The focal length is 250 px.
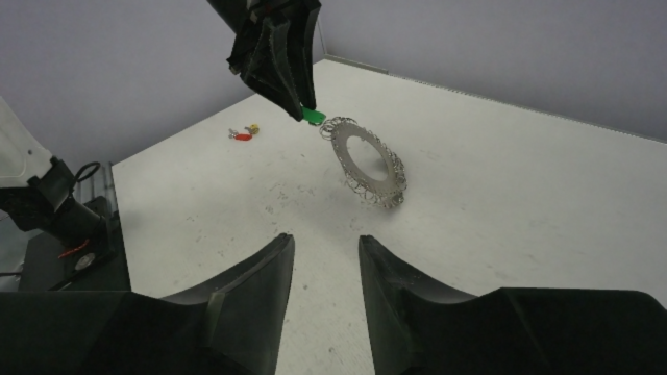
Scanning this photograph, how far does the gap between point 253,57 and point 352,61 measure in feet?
2.050

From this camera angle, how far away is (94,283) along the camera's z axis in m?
0.393

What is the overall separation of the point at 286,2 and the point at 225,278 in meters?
0.254

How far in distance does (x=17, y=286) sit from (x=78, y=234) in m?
0.126

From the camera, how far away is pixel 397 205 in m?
0.373

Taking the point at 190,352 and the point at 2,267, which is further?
the point at 2,267

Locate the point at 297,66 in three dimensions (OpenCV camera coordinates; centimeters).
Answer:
(-4.3, -14.5, 30.1)

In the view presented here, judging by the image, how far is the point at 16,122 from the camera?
33.4 cm

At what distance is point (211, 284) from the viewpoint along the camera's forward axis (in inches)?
3.00

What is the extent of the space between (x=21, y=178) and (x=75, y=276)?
0.164 meters

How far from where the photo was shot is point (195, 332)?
2.02 inches

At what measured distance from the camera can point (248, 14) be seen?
227 millimetres

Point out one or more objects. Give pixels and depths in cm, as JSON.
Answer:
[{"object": "grey round keyring", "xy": [391, 186], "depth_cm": 38.1}]

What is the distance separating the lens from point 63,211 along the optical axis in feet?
1.362

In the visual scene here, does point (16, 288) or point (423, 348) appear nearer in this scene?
point (423, 348)

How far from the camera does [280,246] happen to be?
4.61 inches

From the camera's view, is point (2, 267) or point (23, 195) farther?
point (2, 267)

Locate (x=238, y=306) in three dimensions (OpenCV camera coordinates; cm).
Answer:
(-2.5, 3.1, 6.5)
